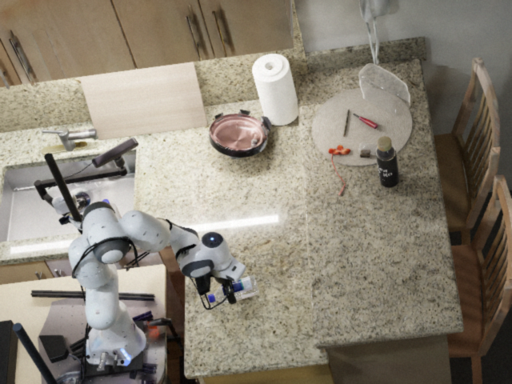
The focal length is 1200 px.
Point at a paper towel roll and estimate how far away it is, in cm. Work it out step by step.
Pixel: (280, 83)
Edges: (258, 94), (294, 85)
Size in the image = √((294 − 258)² + (94 − 85)²) = 37 px
Real size ≈ 14.4 cm
Distance = focal length × real size / size in the image = 1200 × 14.4 / 37 = 467.0 cm
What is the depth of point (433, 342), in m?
4.056
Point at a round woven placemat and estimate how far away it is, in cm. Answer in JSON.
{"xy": [322, 134], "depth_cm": 451.7}
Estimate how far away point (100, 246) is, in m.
3.703
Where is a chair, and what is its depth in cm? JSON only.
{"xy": [455, 209], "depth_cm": 462.7}
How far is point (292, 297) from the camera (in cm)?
426.2
